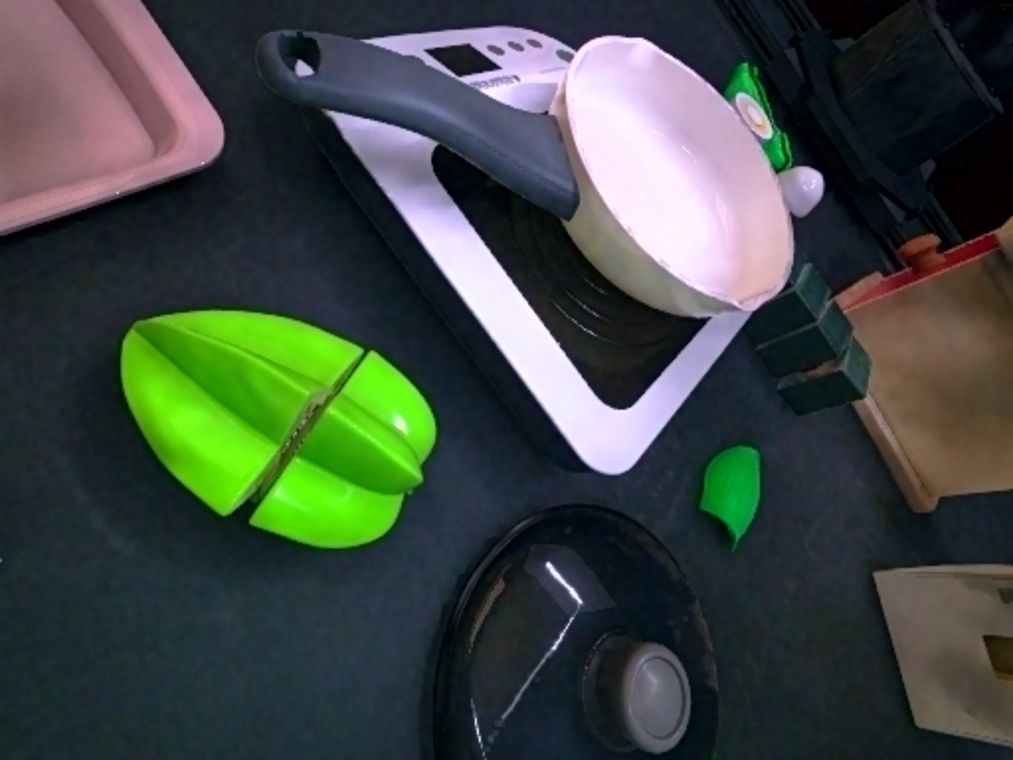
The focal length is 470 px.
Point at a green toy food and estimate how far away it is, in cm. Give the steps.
Pixel: (232, 380)
Endpoints: (162, 462), (265, 314)
Apparent size = √((265 - 162)² + (462 - 314)²) = 180 px
Physical size ≈ 4.3 cm
Depth = focal length × physical size / apparent size = 470 × 4.3 / 180 = 11.2 cm
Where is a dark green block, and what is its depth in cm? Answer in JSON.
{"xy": [780, 313], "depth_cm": 26.6}
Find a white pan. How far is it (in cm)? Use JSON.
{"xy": [725, 228], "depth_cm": 22.1}
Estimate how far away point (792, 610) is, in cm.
22.7
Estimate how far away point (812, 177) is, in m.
0.36
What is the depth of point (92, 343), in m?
0.12
